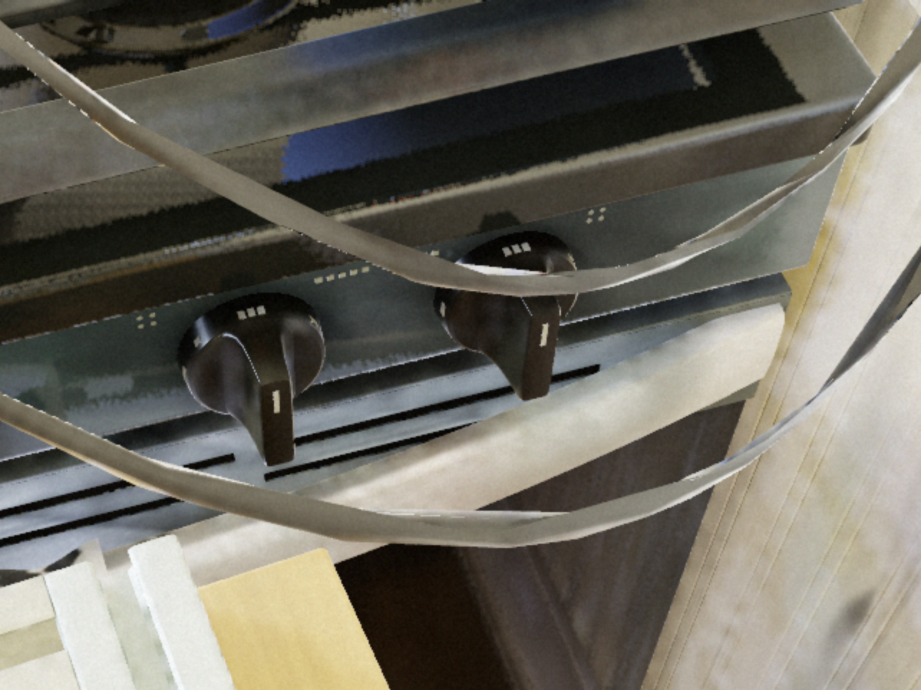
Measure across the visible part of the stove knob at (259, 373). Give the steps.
True size ≈ 5.0 cm
Endpoints: (222, 413), (316, 314)
Size in pixels = sqrt((316 - 222)^2 + (413 - 314)^2) = 137 px
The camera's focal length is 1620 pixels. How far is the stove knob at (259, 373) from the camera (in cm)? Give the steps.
Depth = focal length * true size / size in pixels = 1620 * 5.0 / 137 = 59.1 cm
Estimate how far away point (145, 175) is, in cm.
52.9
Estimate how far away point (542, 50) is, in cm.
50.8
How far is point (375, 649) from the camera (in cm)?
80.5
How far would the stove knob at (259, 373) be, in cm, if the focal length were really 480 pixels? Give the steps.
Depth = focal length * true size / size in pixels = 480 * 5.0 / 137 = 17.5 cm
